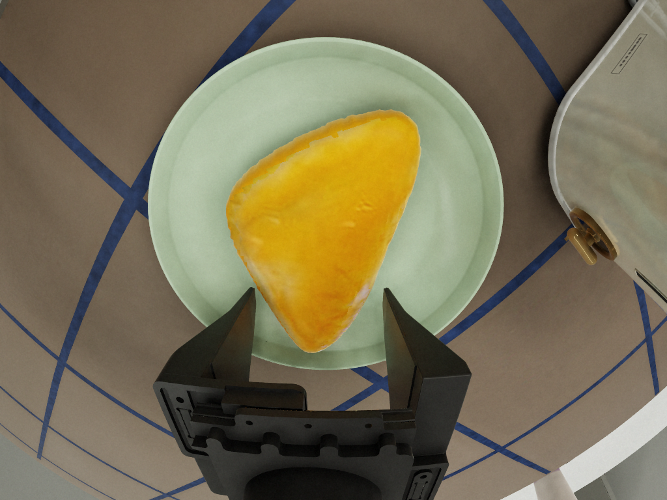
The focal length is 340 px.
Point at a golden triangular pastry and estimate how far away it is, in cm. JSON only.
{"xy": [319, 269], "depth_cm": 16.8}
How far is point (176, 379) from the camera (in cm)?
11.2
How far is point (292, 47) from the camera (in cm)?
13.0
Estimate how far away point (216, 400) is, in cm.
11.5
